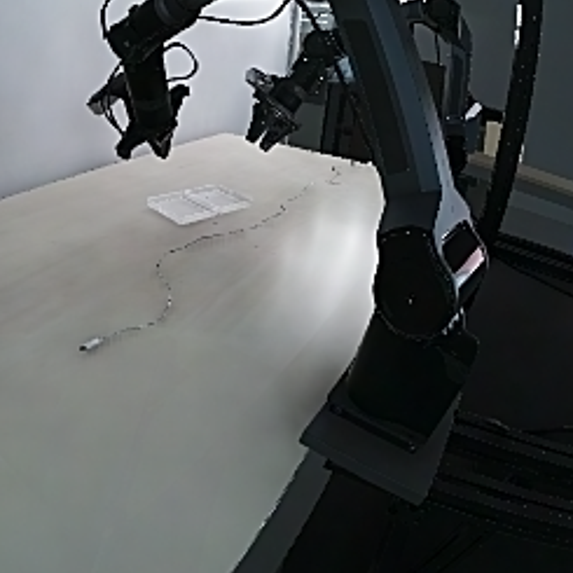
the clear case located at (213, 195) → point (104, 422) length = 59 cm
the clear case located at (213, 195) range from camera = 84 cm
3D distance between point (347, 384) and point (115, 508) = 21 cm
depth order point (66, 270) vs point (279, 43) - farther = point (279, 43)
